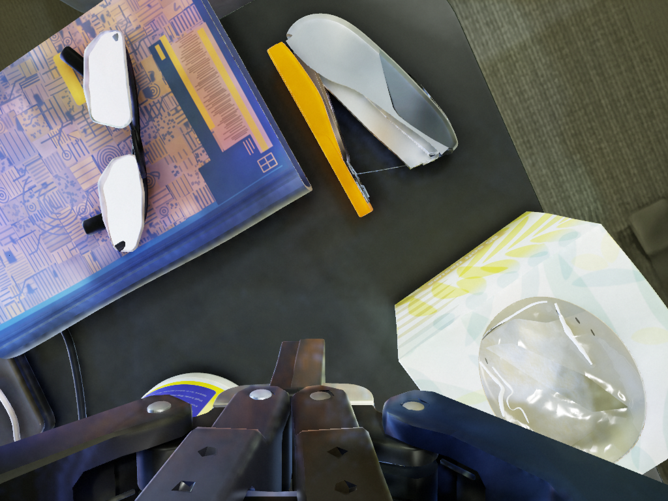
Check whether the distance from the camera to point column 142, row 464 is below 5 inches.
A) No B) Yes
B
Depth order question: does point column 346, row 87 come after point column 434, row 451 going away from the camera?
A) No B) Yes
B
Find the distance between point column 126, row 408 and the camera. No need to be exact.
4 inches
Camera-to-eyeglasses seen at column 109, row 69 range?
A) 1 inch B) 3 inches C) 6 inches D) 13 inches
D
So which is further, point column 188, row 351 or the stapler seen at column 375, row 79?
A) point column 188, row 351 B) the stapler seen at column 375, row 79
A
